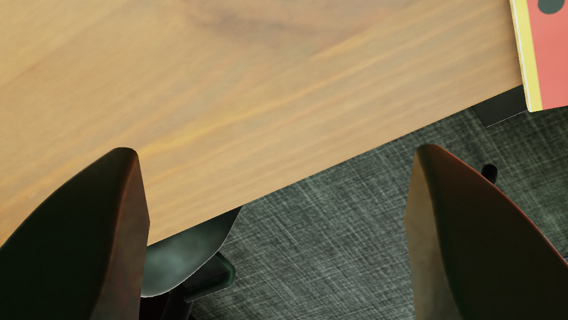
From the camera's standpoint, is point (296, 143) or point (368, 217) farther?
point (368, 217)

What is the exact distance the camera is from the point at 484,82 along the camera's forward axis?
214 mm

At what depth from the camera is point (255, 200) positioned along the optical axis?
130.3cm

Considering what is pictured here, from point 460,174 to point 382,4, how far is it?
0.434 feet

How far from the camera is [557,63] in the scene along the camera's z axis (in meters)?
0.196

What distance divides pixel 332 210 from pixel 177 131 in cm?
105.2

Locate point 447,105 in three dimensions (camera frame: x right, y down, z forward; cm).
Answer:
(5.2, -1.7, 22.1)

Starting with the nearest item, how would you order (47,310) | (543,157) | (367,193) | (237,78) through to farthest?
1. (47,310)
2. (237,78)
3. (543,157)
4. (367,193)

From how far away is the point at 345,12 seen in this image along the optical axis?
0.678 feet

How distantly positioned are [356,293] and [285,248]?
18.1cm

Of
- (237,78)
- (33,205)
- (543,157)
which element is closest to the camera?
(237,78)

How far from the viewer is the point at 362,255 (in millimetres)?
1347

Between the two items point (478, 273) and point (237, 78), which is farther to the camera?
point (237, 78)

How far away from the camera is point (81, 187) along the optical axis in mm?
78

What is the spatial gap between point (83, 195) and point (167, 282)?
1.134 ft

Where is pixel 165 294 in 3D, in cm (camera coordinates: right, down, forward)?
(-23.8, 27.0, 140.6)

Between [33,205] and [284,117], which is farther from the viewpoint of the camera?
[33,205]

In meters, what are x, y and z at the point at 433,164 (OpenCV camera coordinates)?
(0.018, 0.001, 0.082)

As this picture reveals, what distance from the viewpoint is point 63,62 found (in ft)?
0.773

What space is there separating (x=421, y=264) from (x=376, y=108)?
148 millimetres

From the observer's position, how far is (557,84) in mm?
199

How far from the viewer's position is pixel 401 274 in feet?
4.467

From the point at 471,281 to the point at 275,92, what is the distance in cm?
16.7
